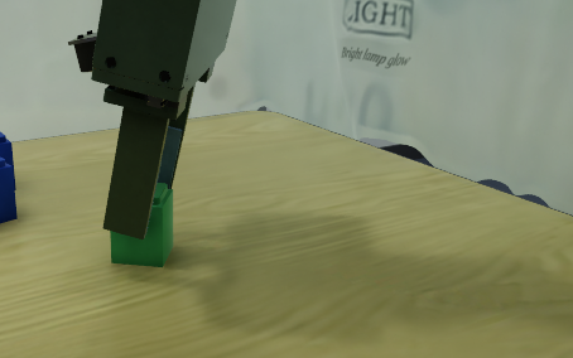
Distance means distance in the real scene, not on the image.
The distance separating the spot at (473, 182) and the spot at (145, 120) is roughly 325 millimetres.
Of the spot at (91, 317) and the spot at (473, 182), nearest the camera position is the spot at (91, 317).
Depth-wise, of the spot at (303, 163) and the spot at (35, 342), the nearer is the spot at (35, 342).
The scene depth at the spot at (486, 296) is 410 millimetres.
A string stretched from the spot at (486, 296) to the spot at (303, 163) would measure 250 millimetres.
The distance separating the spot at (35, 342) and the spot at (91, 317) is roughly 34 millimetres.
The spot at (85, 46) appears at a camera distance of 380 millimetres.
